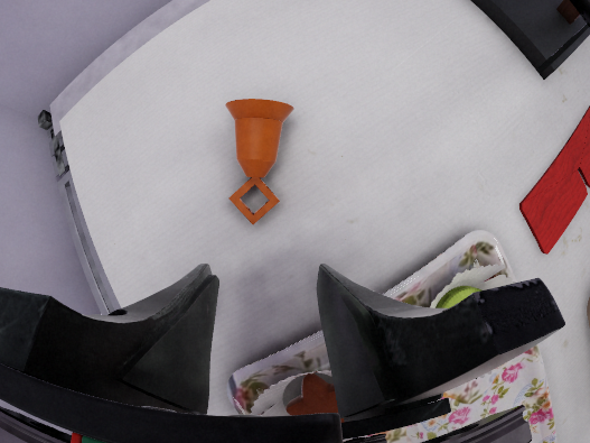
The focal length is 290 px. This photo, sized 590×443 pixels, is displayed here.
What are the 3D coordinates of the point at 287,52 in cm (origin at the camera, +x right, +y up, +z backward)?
(-0.5, 13.6, -20.3)

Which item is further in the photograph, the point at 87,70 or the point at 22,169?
the point at 87,70

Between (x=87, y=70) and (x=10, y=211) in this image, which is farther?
(x=87, y=70)

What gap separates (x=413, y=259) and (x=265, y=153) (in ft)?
0.394

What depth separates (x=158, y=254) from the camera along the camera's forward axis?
199 mm

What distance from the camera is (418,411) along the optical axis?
0.063m

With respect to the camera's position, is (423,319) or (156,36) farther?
(156,36)

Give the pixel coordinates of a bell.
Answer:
[252,144]

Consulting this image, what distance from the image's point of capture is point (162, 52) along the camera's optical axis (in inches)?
8.48

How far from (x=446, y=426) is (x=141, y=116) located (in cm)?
36.0

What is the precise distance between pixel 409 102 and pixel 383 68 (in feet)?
0.112

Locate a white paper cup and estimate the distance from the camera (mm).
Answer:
[459, 278], 157 mm

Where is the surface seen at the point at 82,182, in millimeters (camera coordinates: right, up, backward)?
(-197, 34, -212)

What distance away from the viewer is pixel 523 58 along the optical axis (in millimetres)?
183

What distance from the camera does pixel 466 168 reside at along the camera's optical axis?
183 millimetres

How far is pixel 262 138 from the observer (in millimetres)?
167

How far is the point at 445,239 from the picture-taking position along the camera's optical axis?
0.181m

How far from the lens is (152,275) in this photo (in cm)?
19.8

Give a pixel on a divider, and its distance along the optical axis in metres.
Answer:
(558, 208), 0.167 metres

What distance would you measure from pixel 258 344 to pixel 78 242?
197mm
